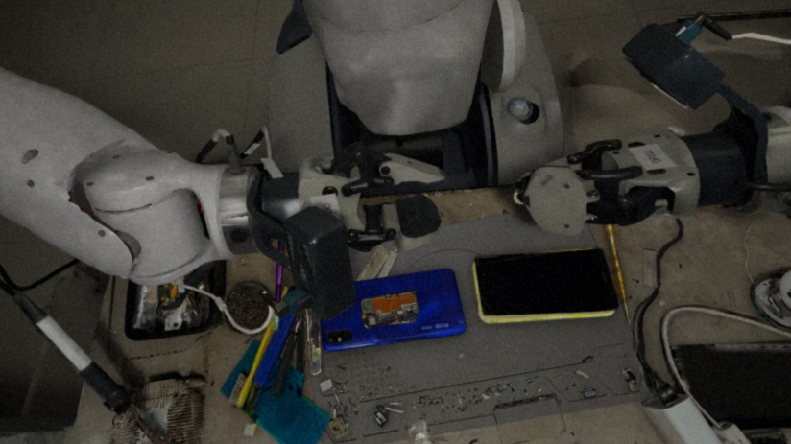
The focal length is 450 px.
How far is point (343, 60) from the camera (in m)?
0.488
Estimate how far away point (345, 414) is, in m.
0.484
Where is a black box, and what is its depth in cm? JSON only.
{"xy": [213, 313], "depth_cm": 50.7}
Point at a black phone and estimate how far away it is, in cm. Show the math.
Pixel: (580, 283)
Endpoints: (478, 287), (612, 279)
Size in pixels = √((612 - 478)² + (287 - 279)²) = 134 px
Physical size ≈ 14.2 cm
Distance from the camera = focal length × physical size / size in pixels = 450 × 14.2 / 134 = 47.7 cm
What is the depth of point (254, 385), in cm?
50.6
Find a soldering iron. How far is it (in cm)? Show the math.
Pixel: (123, 402)
Endpoints: (14, 295), (137, 418)
Size in pixels = √((137 - 14)² + (418 - 295)²) = 174 px
Physical size ≈ 15.8 cm
Distance from the camera = focal length × physical size / size in pixels = 450 × 15.8 / 174 = 40.9 cm
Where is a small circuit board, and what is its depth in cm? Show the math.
Pixel: (403, 303)
Endpoints: (362, 314), (418, 305)
Size in pixels = √((418 - 362)² + (314 - 305)²) = 57 px
Physical size ≈ 6.6 cm
Distance from the camera = focal length × physical size / size in pixels = 450 × 6.6 / 57 = 52.1 cm
